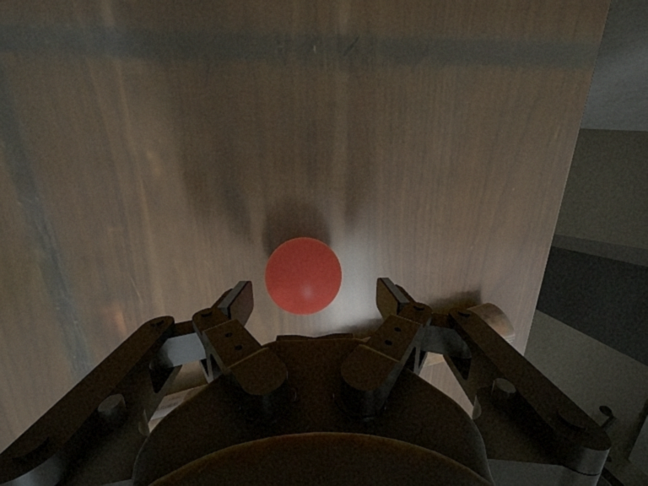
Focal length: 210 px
Please tell me the depth of point column 572, row 462 as seen from the camera. Report lengths in metres.
~0.048 m.
As seen in the photo, which lies farther from the camera: point column 82, row 408 or point column 224, row 129?
Point column 224, row 129.
Tell me the distance between the camera and the red ball at column 297, row 262. Report lengths in metres.
~0.148 m.
please estimate depth for point column 522, row 77
Report lengths in metres.
~0.182 m.
Compute the depth of point column 39, row 159 in camera coordinates. Report lengths in metres.
~0.173 m.
How much is the distance from point column 529, row 25 to the red ball at column 297, row 262 (metres)?
~0.267 m.
Is point column 529, row 25 less than 0.33 m out from the lens?
Yes.
Estimate the camera's range to point column 453, row 191. Report lengths in metres.
~0.200 m.
